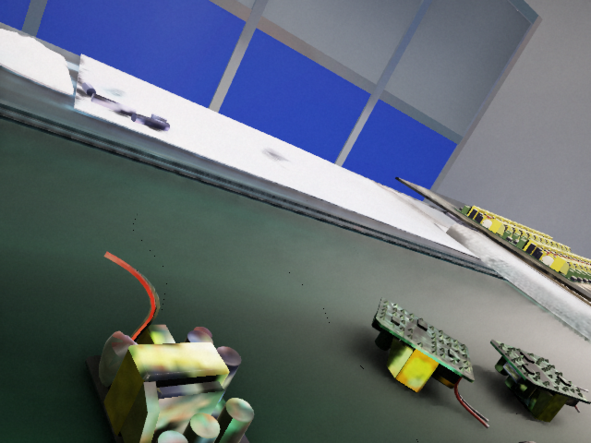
- how far apart the white rectangular strip located at (404, 213) and the green circuit board located at (534, 380)
I need it in centimetres. Round it.
- The distance is about 41 cm.
- Estimate the camera's range to the green circuit board located at (534, 380). I need it in centimetres. Round it.
- It's 23 cm away.
- Which has more distance from the camera: the point at (516, 424) or the white rectangular strip located at (404, 213)?
- The white rectangular strip located at (404, 213), it's more distant.
- the depth at the point at (0, 35) (centimetres)? Round it.
- Roughly 37 cm from the viewpoint.
- Need depth of the point at (105, 420) from the camera. I need it in centimetres. Round it.
- Somewhere near 11 cm.
- Compute the depth of the point at (232, 328) in camera coordinates. I need it in centimetres. Round it.
- 18 cm from the camera.
